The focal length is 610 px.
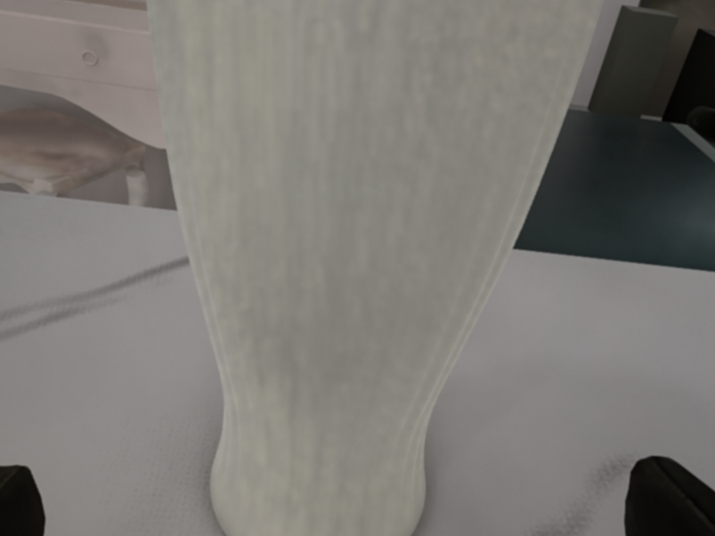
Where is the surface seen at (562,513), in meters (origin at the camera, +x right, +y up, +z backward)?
(0.075, -0.090, -0.224)

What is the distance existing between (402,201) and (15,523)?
0.255 feet

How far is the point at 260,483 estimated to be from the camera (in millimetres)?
184

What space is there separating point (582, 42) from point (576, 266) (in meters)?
0.270

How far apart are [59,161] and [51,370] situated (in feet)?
3.652

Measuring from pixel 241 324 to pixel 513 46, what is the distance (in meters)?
0.083

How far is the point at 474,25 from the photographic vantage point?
0.301 ft

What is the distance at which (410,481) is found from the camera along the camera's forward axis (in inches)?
7.79

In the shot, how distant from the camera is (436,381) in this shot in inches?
6.35

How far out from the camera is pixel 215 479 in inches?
8.33

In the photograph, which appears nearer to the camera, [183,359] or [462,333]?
[462,333]

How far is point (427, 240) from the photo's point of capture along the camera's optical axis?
11.7cm

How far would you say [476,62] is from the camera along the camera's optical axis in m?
0.096

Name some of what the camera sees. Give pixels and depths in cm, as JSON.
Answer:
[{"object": "dressing stool", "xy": [25, 147], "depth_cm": 125.5}, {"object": "white vase", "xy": [334, 188], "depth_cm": 10.7}]

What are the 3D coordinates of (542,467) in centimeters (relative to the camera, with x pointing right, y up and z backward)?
(7.3, -7.8, -24.0)

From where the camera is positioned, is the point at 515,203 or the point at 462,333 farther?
the point at 462,333

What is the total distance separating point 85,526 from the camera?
202 mm

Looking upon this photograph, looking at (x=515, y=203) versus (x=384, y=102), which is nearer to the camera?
(x=384, y=102)
